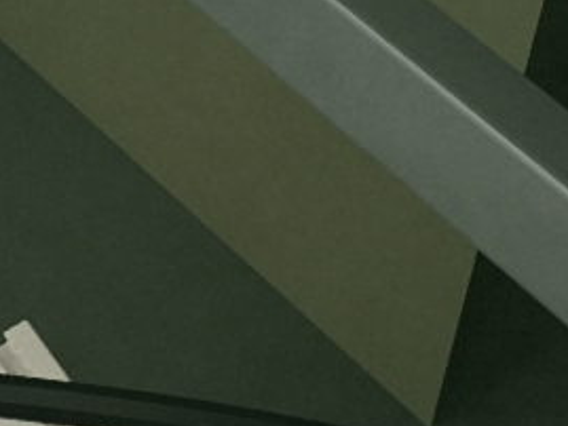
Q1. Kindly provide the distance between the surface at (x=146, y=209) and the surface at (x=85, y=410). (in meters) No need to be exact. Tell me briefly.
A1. Looks like 1.6 m.

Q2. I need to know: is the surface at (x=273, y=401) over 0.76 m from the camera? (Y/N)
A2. Y

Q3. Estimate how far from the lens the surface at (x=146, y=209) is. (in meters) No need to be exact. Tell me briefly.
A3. Estimated at 1.8 m.

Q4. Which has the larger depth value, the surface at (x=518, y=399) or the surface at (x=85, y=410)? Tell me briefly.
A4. The surface at (x=518, y=399).

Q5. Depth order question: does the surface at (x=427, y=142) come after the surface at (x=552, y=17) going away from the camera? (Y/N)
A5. N

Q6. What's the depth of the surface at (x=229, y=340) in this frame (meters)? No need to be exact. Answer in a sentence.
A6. Its depth is about 1.8 m.

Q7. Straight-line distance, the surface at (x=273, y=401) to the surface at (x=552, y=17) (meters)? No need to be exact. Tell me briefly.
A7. Close to 0.6 m.

